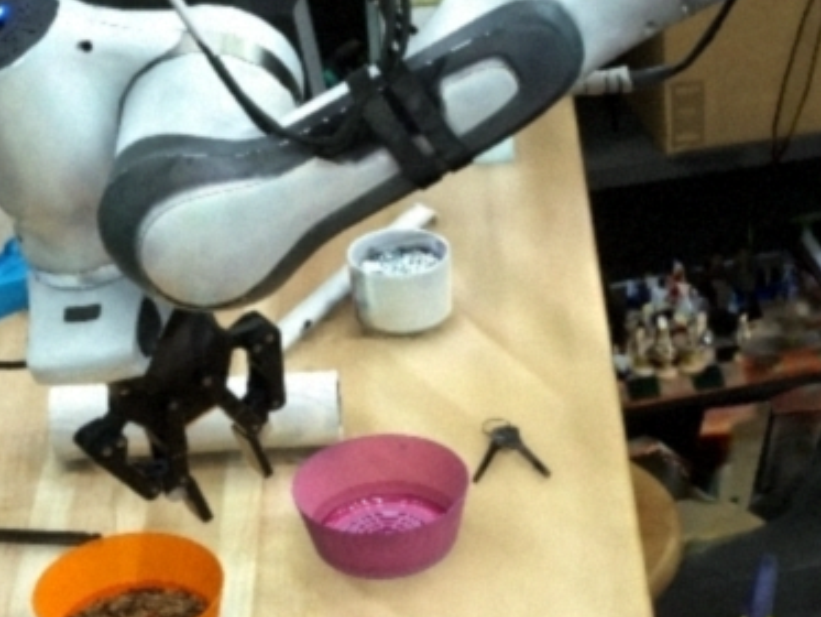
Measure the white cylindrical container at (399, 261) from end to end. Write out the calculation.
Actual size ≈ 7.8 cm
Endpoints: (350, 282), (451, 282)
Apparent size = 451 - 350 = 101 px
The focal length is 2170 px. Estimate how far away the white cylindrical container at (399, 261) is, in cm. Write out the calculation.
Distance from the camera = focal length × actual size / apparent size = 2170 × 7.8 / 101 = 167.6 cm
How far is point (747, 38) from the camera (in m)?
2.485
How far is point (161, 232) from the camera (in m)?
1.060
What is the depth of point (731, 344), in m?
2.800
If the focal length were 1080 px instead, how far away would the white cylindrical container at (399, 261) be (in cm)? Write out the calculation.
Distance from the camera = focal length × actual size / apparent size = 1080 × 7.8 / 101 = 83.4 cm
